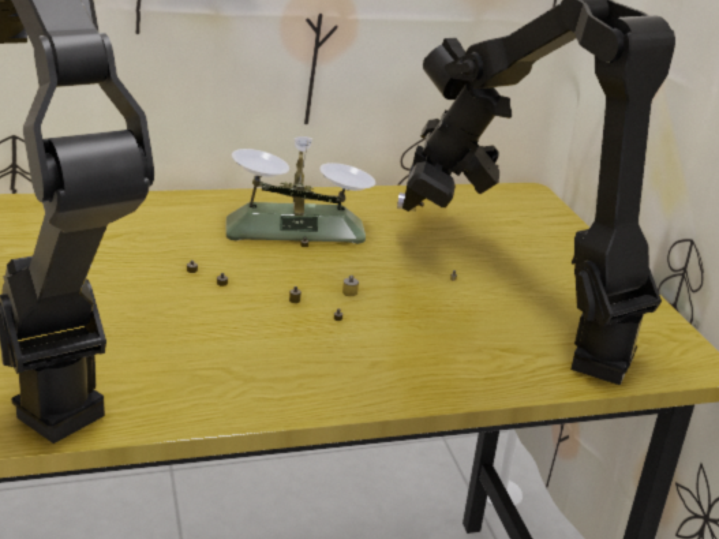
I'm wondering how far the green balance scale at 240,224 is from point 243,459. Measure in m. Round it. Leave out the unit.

0.9

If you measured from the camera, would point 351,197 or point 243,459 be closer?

point 351,197

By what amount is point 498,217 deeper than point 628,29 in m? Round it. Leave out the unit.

0.5

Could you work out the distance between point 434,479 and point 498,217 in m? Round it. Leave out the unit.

0.8

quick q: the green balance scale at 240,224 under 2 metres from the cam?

Yes.

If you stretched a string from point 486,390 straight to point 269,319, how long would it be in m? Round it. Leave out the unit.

0.3

